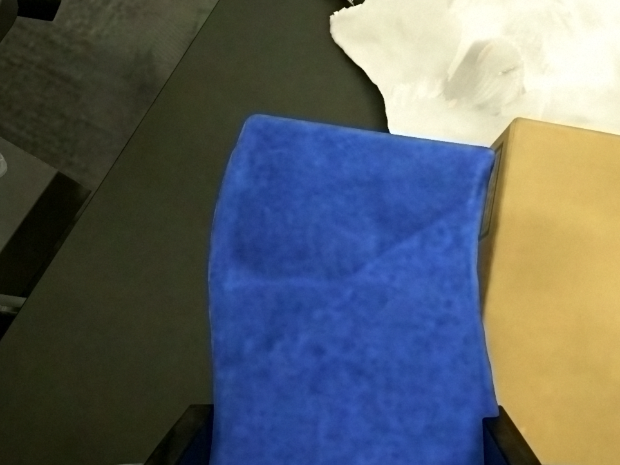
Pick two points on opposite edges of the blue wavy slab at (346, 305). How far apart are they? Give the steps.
True size: about 6.4 cm
Opposite edges: (208, 303), (480, 307)
Size in pixels = sqrt((480 - 208)^2 + (307 - 303)^2) = 272 px
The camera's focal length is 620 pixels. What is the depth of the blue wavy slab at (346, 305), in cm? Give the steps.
Depth = focal length * true size / size in pixels = 620 * 6.4 / 272 = 14.6 cm
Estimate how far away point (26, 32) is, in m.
1.310
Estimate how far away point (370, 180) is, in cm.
15.6
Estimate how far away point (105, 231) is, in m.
0.481
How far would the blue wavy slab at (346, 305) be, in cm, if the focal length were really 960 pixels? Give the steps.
Depth = focal length * true size / size in pixels = 960 * 6.4 / 272 = 22.6 cm
